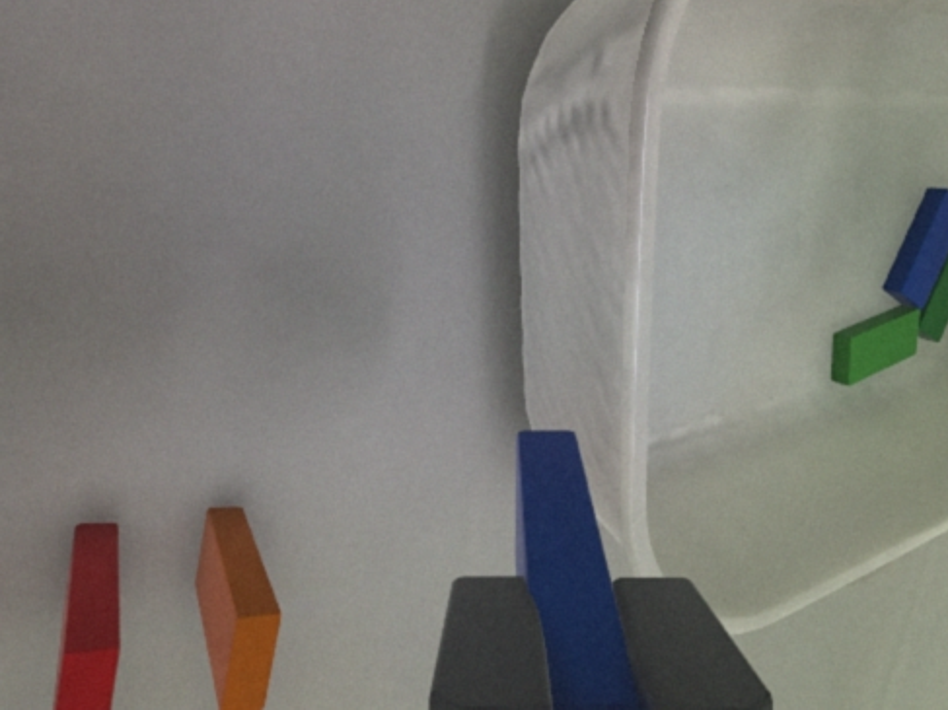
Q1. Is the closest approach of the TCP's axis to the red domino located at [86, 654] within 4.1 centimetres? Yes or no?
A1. No

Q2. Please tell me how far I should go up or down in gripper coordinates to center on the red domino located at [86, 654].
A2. 2.1 centimetres down

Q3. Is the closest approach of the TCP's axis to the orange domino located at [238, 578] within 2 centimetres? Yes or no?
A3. No

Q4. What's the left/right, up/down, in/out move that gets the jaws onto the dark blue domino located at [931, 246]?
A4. 15.6 centimetres right, 5.2 centimetres up, 18.8 centimetres forward

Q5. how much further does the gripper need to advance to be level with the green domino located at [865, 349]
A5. 18.0 centimetres

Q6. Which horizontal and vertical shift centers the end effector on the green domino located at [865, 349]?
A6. 12.8 centimetres right, 1.4 centimetres up

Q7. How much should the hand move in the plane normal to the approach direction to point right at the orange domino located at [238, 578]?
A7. 5.5 centimetres left, 1.9 centimetres down

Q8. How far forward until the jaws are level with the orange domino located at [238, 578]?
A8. 5.9 centimetres

